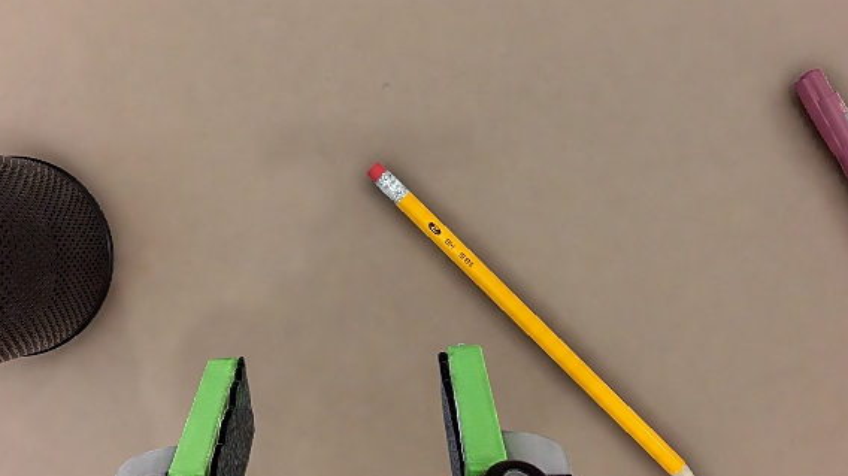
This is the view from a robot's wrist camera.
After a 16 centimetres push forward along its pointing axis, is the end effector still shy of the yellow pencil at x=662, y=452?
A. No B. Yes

A

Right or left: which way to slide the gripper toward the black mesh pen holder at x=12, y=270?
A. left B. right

A

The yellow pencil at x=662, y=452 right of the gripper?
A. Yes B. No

A

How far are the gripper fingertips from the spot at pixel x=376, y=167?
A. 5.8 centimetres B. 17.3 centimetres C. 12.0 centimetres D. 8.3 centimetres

C

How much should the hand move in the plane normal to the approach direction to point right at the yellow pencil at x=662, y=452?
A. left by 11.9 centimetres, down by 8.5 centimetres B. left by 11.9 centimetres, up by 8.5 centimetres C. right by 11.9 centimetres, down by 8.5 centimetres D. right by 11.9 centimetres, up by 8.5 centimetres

C

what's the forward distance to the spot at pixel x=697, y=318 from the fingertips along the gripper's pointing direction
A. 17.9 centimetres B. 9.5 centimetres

B

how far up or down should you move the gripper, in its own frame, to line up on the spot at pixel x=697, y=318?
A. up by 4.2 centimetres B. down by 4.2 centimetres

B

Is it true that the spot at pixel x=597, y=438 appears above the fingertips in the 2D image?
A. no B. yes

A

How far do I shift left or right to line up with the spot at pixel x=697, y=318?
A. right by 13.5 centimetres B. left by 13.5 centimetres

A

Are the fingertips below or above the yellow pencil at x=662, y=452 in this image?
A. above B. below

A

